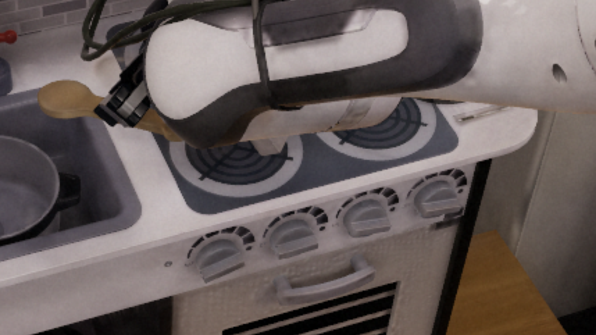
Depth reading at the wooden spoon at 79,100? 114.5 centimetres
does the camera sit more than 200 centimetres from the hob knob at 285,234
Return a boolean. false
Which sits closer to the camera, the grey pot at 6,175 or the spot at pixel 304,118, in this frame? the spot at pixel 304,118
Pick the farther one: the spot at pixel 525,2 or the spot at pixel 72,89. the spot at pixel 72,89
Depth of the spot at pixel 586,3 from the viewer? 65.5 centimetres
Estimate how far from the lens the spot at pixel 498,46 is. 68.9 centimetres
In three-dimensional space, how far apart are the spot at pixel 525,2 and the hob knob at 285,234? 54.3 centimetres
